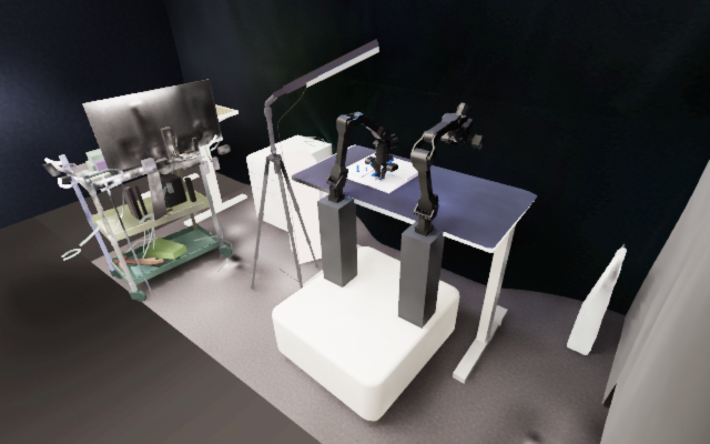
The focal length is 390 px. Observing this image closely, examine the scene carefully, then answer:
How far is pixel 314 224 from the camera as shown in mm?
2769

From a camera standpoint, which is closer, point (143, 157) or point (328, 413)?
point (328, 413)

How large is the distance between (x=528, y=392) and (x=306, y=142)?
7.794 feet

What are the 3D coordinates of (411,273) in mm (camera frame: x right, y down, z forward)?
(256, 236, 1779)

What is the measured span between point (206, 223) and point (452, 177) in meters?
2.226

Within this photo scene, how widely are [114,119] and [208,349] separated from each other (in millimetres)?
1404

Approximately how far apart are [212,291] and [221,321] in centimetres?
31.0

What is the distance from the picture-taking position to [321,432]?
1.820 metres

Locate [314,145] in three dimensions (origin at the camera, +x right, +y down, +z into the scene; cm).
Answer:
(-33.2, -62.3, 319.4)

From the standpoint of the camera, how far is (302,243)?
2.807m

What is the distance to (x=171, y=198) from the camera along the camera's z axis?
2.629m

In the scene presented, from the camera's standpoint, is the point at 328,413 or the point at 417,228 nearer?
the point at 417,228

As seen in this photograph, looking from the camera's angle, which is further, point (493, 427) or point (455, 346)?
point (455, 346)

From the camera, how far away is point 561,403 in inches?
75.34

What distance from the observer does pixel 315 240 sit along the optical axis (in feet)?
9.315

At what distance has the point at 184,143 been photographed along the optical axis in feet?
8.298

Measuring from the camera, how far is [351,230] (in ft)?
6.716
